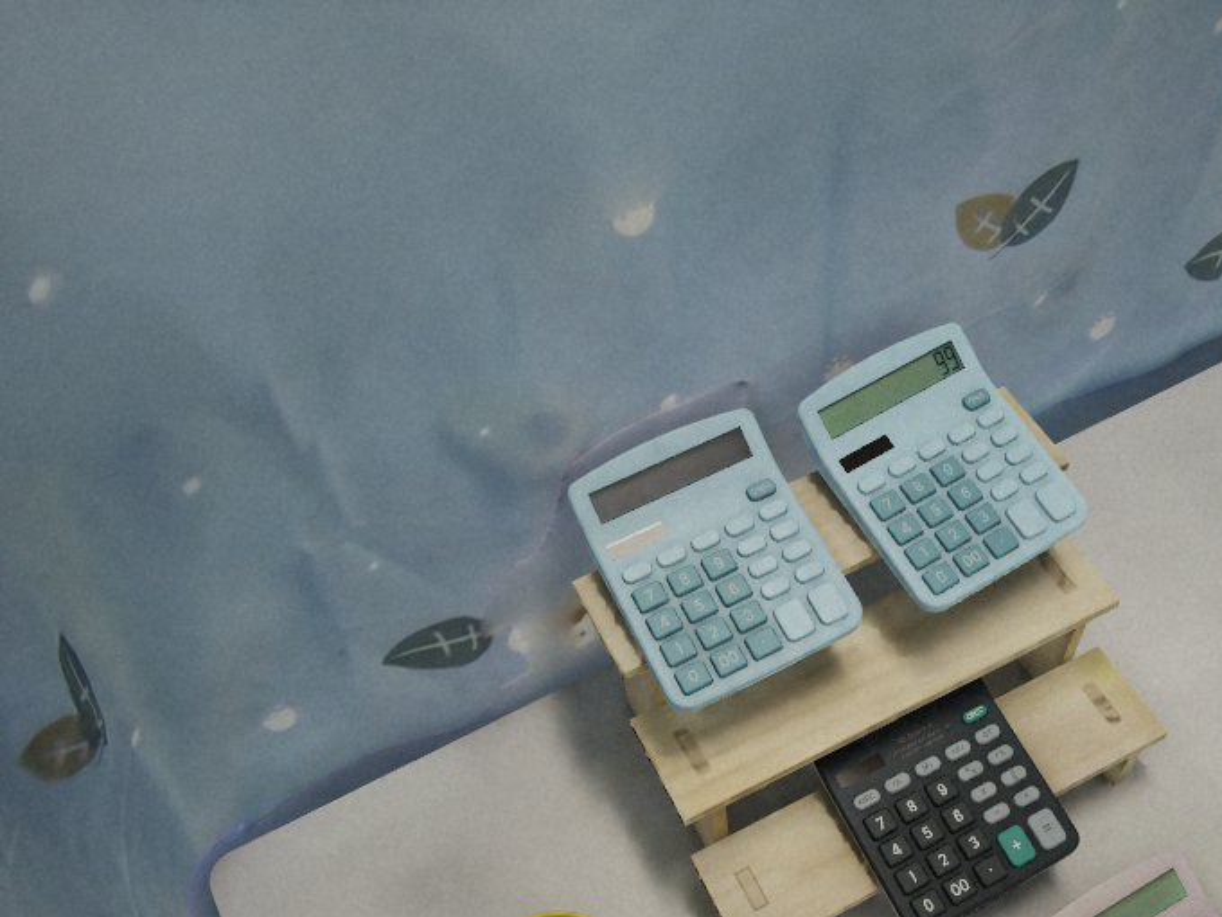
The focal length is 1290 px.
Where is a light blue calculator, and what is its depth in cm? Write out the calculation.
Position in the image: (707, 579)
Edge pixels: (652, 438), (774, 672)
Size in pixels = √((774 − 652)² + (672 − 438)²) = 264 px
Actual size ≈ 15.1 cm
Distance = focal length × actual size / size in pixels = 1290 × 15.1 / 264 = 73.8 cm
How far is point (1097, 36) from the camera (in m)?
0.70
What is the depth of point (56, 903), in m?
0.60
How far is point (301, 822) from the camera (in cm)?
86.6
